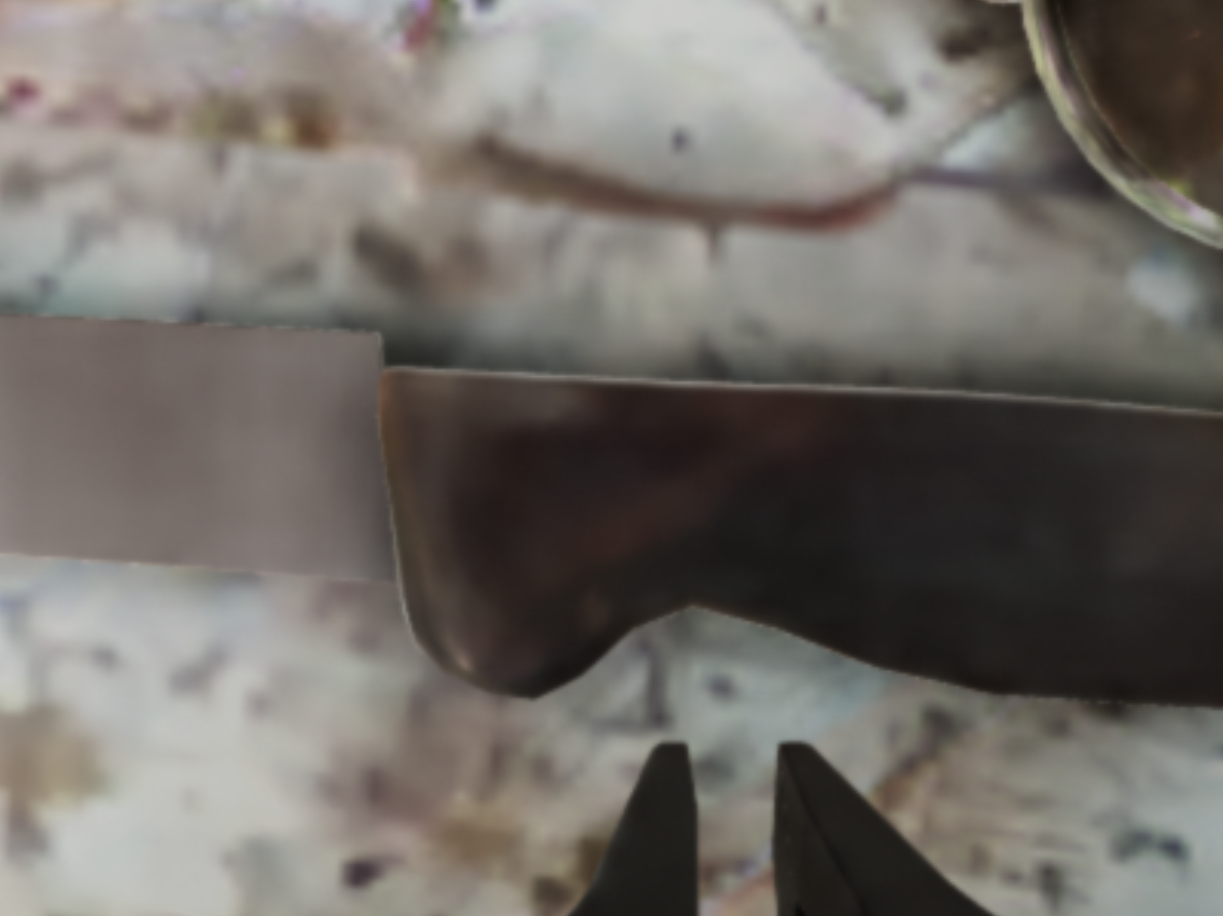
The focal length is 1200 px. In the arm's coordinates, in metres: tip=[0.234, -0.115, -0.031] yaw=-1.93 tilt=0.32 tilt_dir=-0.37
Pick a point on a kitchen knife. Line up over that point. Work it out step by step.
Kitchen knife: at (520, 533)
Where the gripper would land: (707, 692)
Offset right in the picture ~ -0.023 m
Offset up in the picture ~ 0.024 m
Picture right, in the arm's axes = (cos(yaw), sin(yaw)) = (cos(-1.93), sin(-1.93)) = (-0.352, -0.936)
Picture up, in the arm's axes = (-sin(yaw), cos(yaw)) = (0.936, -0.352)
Move = offset right * picture right + offset up * picture up = -0.023 * (-0.352, -0.936) + 0.024 * (0.936, -0.352) = (0.031, 0.013) m
New position = tip + move = (0.234, -0.115) + (0.031, 0.013) = (0.265, -0.102) m
Distance to move = sqrt(0.031**2 + 0.013**2) = 0.034 m
Lined up before the move (within 0.02 m)? 0.034 >= 0.02, so no
